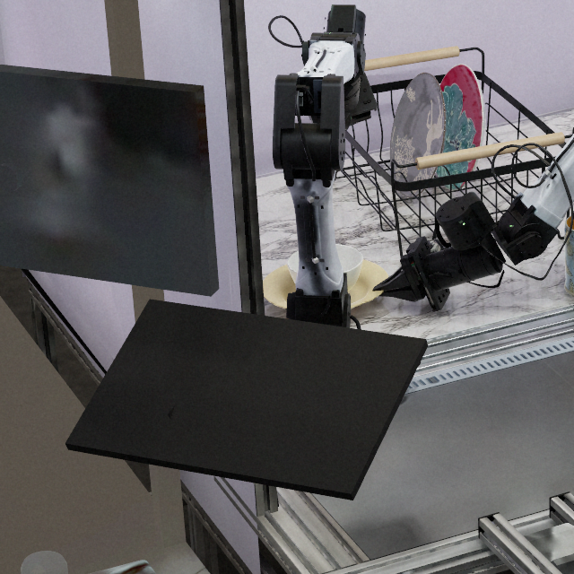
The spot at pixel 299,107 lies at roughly 2.80 metres from the camera.
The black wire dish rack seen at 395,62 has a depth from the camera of 3.67 metres.
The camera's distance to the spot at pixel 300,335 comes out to 2.31 metres.
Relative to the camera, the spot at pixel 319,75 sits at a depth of 2.86 metres.
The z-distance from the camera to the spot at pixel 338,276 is 2.96 metres.
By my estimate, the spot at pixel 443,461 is 2.83 metres from the camera.
